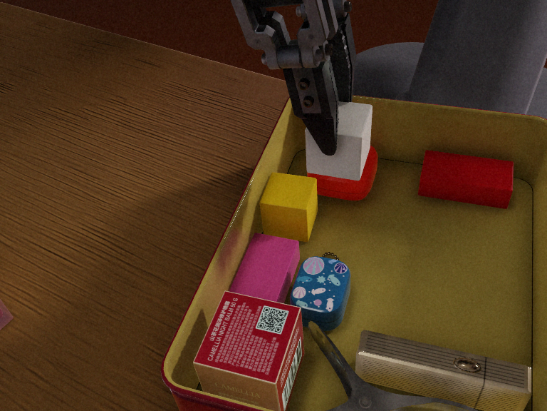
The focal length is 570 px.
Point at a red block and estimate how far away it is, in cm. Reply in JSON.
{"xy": [483, 190], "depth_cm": 38.2}
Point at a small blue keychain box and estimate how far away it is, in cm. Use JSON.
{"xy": [317, 303], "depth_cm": 32.3}
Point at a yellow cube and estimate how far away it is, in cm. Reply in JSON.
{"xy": [283, 199], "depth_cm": 36.7}
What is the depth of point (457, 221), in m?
0.39
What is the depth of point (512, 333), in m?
0.32
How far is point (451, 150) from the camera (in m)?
0.41
